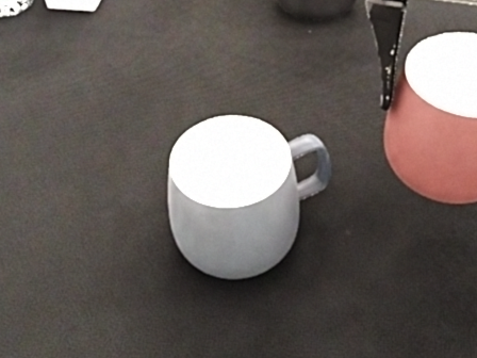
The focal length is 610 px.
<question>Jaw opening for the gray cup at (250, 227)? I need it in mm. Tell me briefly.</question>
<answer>About 93 mm.</answer>
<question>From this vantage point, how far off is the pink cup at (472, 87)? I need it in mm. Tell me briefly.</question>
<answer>437 mm, roughly.</answer>
